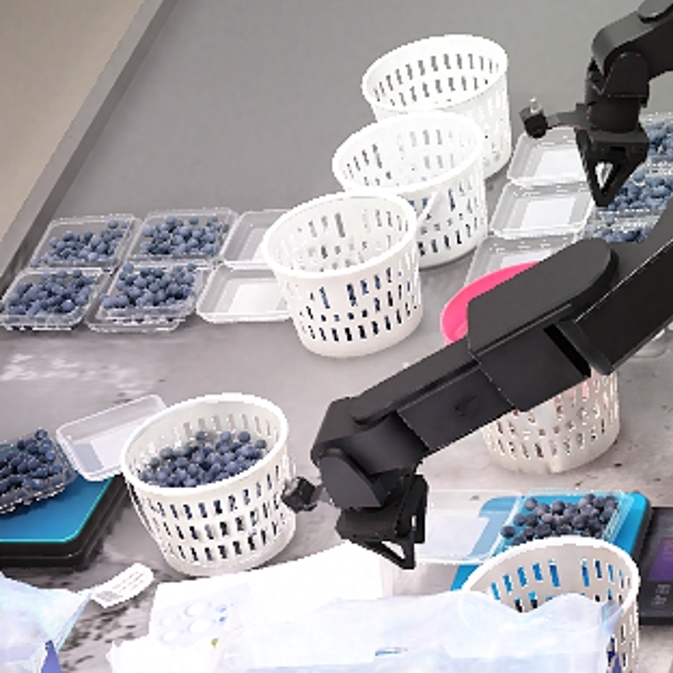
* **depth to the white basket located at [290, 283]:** 4.5 m.
